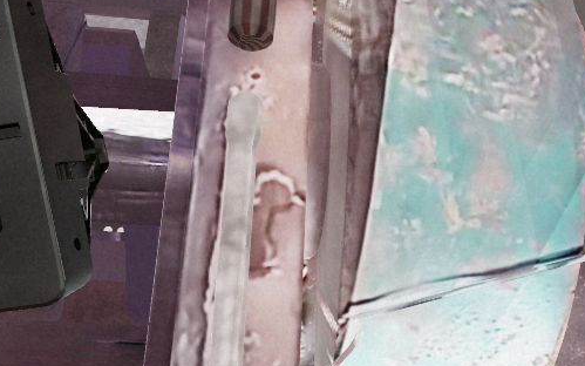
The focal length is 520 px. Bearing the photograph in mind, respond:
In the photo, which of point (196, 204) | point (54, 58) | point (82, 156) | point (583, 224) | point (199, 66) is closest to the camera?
point (82, 156)

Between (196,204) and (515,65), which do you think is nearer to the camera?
(196,204)

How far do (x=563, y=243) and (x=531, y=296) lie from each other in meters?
0.039

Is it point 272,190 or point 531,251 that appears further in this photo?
point 531,251

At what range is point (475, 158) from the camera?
0.325 metres

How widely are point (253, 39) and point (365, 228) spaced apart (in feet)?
0.489

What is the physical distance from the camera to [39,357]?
571 mm

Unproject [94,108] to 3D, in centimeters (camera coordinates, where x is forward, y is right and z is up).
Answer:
(33.2, -12.8, 4.8)

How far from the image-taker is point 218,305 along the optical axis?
0.184 m

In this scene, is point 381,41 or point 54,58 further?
point 381,41

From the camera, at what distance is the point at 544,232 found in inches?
12.79

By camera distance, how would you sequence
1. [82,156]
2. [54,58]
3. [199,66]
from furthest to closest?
[199,66]
[54,58]
[82,156]

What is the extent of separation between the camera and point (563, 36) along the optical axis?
1.133ft

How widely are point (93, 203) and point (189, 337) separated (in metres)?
0.210

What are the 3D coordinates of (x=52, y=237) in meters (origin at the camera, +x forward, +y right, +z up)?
(0.091, -0.043, -0.010)

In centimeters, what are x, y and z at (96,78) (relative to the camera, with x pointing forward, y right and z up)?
(35.9, -13.6, 7.2)

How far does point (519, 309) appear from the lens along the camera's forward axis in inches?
13.16

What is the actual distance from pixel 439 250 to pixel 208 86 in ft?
0.601

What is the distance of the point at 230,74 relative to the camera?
0.769 feet

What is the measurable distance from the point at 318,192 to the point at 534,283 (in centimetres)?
21.5

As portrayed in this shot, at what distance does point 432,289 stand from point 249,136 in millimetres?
186

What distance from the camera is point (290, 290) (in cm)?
20.3

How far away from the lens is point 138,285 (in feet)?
1.906
